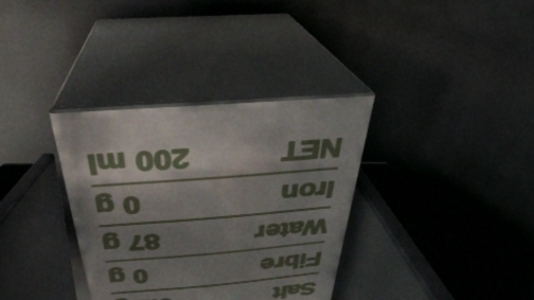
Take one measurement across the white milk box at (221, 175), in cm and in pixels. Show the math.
True size ≈ 3.7 cm
Opposite edges: (62, 175), (357, 175)
Size in pixels = 357 - 62 = 295 px
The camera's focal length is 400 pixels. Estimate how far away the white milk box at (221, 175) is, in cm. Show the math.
Depth = focal length · true size / size in pixels = 400 · 3.7 / 295 = 5.0 cm
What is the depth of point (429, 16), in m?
0.062
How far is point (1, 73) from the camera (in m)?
0.075
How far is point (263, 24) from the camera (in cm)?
7.1
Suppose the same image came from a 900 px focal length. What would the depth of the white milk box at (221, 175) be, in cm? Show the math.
Depth = focal length · true size / size in pixels = 900 · 3.7 / 295 = 11.3 cm
